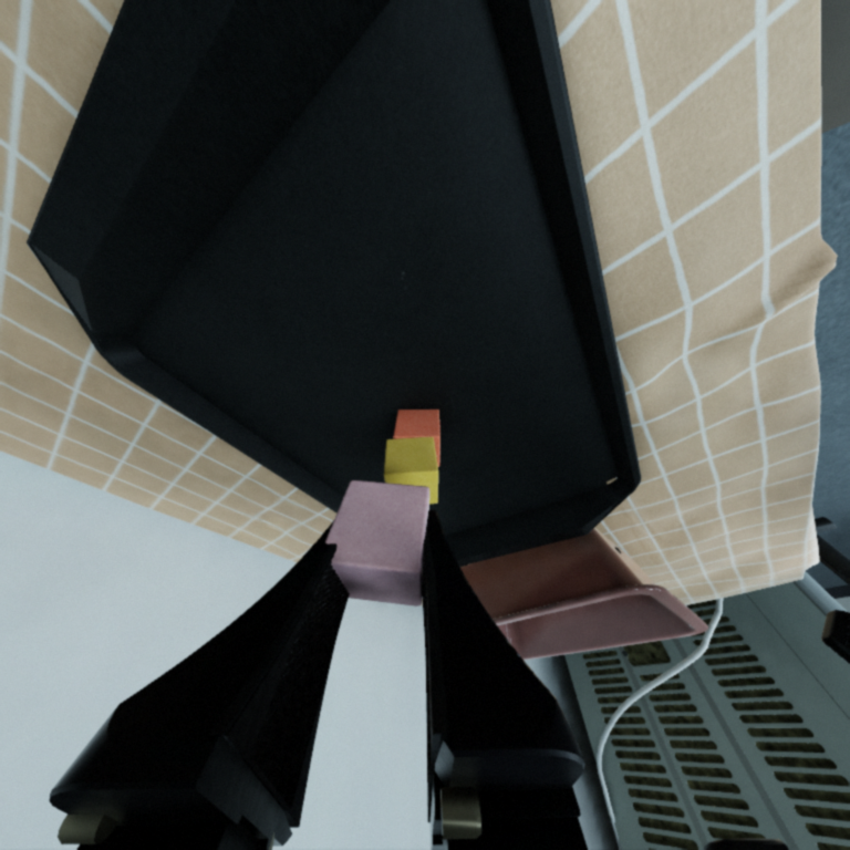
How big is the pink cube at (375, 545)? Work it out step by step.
True size ≈ 4.5 cm
Endpoints: (371, 600), (381, 482)
Size in pixels = √((381 - 371)² + (600 - 482)²) = 118 px
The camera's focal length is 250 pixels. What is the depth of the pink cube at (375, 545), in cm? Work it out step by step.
Distance from the camera = focal length · true size / size in pixels = 250 · 4.5 / 118 = 9.5 cm
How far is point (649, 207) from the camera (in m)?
0.130
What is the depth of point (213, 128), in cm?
10.2
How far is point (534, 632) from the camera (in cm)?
43.6
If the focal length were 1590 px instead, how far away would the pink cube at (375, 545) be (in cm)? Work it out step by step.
Distance from the camera = focal length · true size / size in pixels = 1590 · 4.5 / 118 = 60.6 cm
